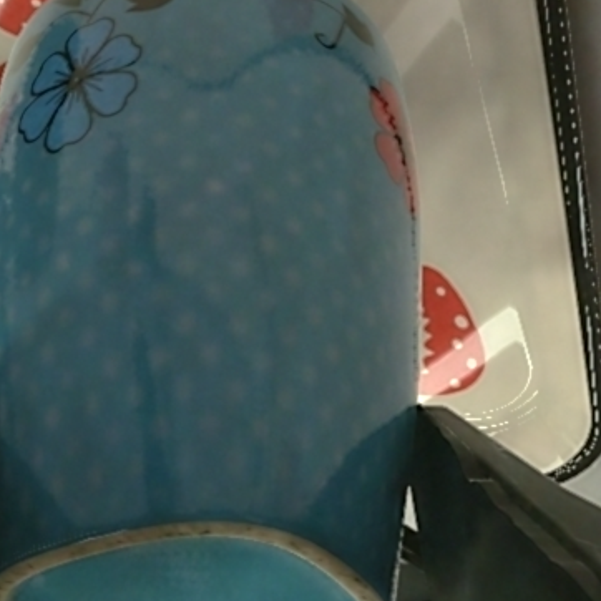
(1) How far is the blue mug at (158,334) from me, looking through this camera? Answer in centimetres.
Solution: 11.9 cm
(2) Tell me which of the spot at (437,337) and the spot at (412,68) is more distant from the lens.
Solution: The spot at (437,337)
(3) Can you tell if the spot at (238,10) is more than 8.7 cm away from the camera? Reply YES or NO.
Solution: YES
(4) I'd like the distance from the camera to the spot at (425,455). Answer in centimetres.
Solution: 14.2 cm
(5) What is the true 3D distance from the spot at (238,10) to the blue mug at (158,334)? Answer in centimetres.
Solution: 6.2 cm
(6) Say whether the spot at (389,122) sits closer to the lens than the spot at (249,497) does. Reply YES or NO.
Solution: NO
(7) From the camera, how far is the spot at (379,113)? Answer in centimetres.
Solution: 15.8 cm
